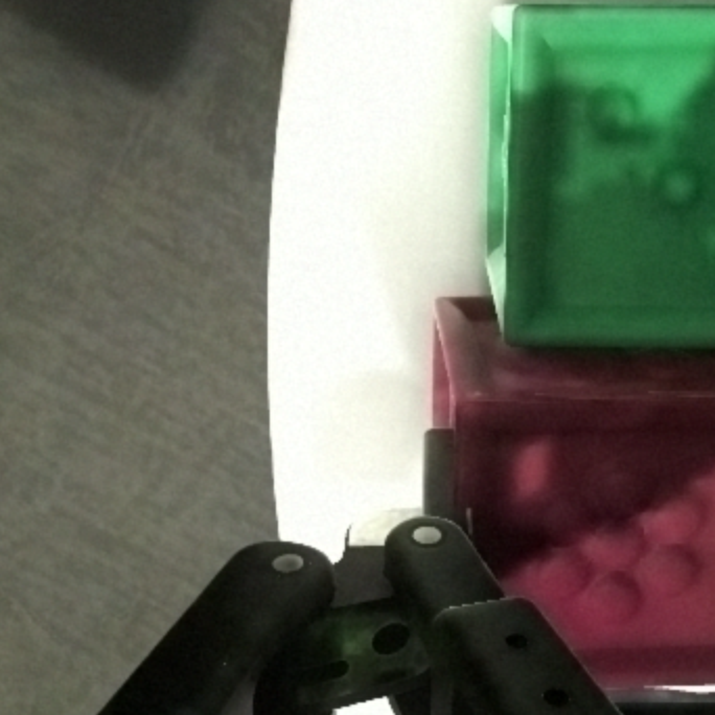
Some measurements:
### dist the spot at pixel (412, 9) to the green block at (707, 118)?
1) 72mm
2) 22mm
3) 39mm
1

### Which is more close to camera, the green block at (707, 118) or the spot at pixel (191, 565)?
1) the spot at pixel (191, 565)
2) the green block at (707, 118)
2

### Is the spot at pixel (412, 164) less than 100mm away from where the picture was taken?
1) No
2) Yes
1

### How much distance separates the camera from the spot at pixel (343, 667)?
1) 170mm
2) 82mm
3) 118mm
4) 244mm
3

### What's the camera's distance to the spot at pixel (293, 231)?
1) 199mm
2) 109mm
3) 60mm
1

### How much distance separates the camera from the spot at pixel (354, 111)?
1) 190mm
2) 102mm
1

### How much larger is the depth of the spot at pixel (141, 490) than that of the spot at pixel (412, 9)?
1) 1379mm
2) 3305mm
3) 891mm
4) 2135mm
3

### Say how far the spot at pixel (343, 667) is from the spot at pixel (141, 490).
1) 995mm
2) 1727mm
1

